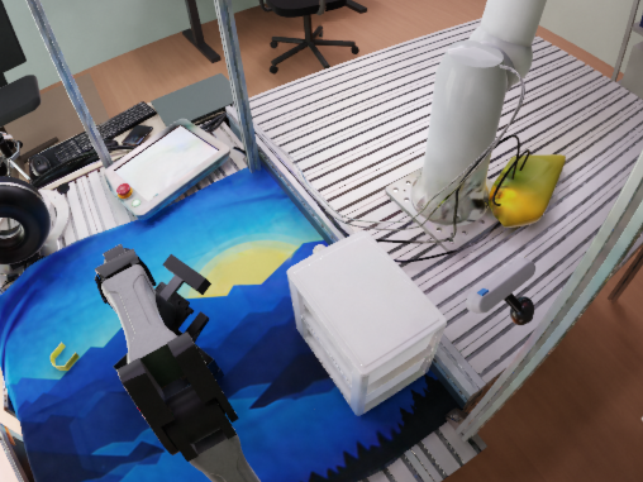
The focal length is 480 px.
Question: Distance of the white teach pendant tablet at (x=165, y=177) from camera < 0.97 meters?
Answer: No

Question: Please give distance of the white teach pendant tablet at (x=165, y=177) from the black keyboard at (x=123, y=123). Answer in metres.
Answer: About 0.38 meters

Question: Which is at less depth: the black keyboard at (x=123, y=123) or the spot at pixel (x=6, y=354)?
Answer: The spot at pixel (x=6, y=354)

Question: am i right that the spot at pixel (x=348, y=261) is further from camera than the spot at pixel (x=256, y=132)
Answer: No

